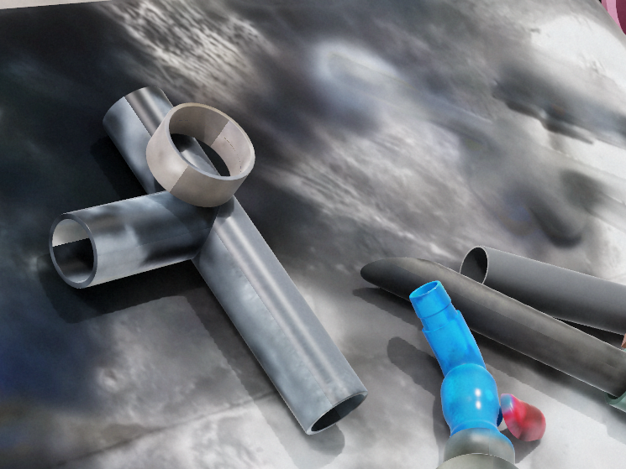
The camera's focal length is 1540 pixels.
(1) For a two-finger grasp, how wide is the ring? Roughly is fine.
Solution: 4 cm
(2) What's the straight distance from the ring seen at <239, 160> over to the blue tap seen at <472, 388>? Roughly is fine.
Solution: 15 cm
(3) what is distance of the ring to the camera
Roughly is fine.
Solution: 69 cm
